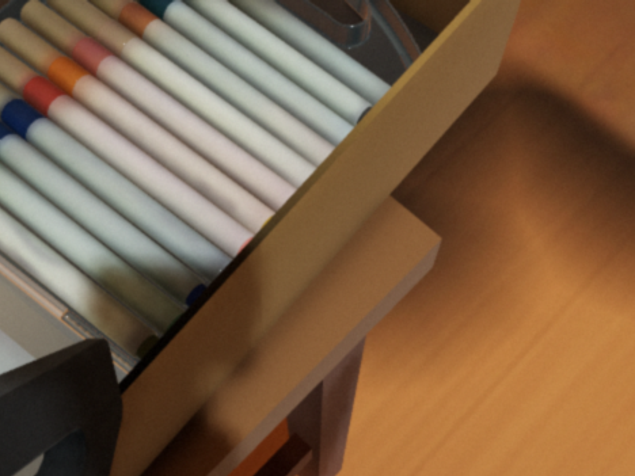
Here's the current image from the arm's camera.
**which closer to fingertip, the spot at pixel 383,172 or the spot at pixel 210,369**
spot at pixel 210,369

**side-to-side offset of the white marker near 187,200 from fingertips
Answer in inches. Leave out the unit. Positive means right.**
-2.8

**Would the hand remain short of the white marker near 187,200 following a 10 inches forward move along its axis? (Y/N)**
N

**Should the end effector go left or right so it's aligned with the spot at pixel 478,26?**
right

